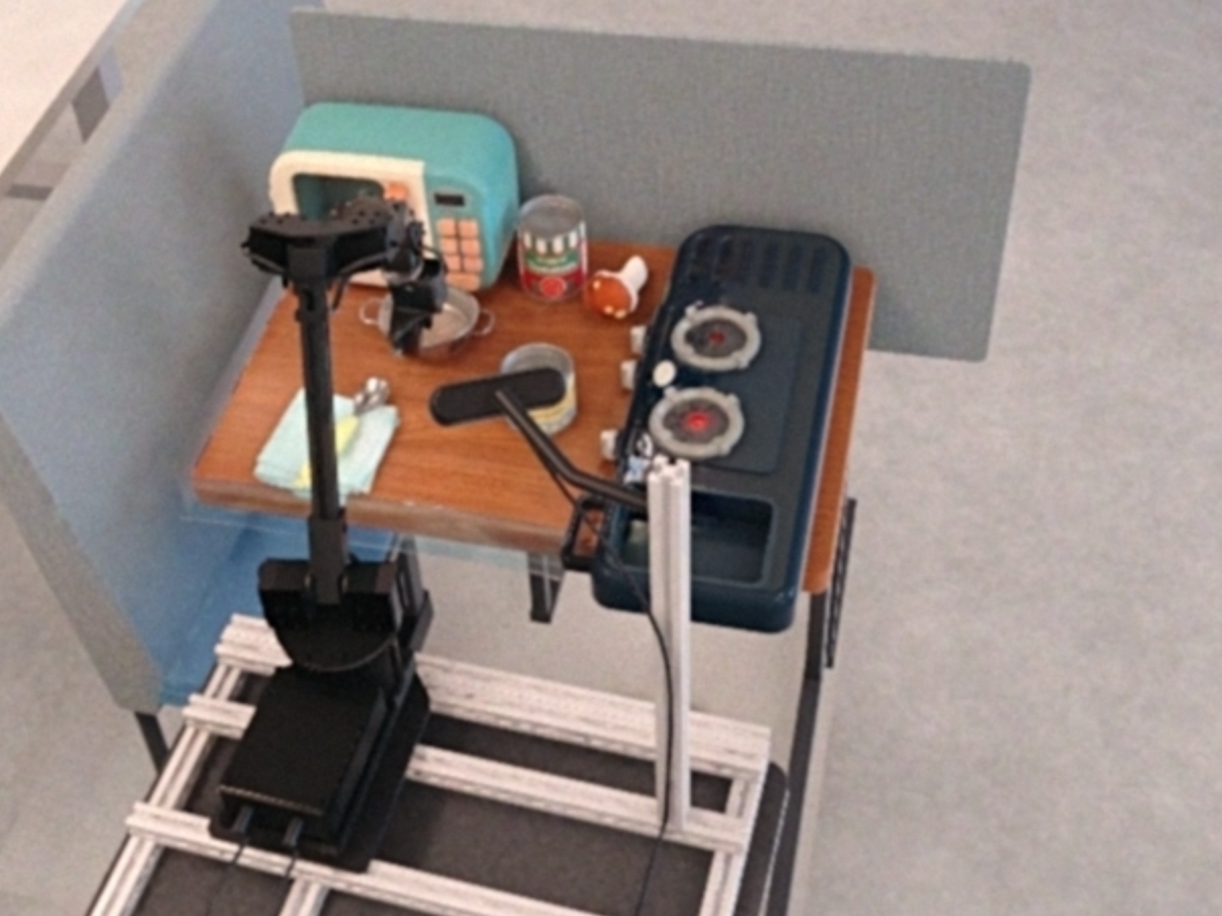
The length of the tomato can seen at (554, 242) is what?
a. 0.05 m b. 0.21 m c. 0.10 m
c.
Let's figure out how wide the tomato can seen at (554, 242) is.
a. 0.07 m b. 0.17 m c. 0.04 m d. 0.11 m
a.
